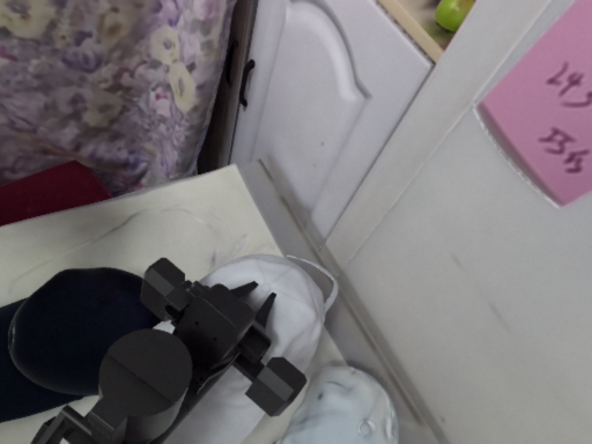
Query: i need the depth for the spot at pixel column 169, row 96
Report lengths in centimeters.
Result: 92.7
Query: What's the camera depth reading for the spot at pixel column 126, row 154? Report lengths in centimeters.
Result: 105.6
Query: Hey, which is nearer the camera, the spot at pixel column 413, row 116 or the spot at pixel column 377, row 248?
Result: spot at pixel column 413, row 116
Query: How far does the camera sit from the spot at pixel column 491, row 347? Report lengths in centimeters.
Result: 52.8
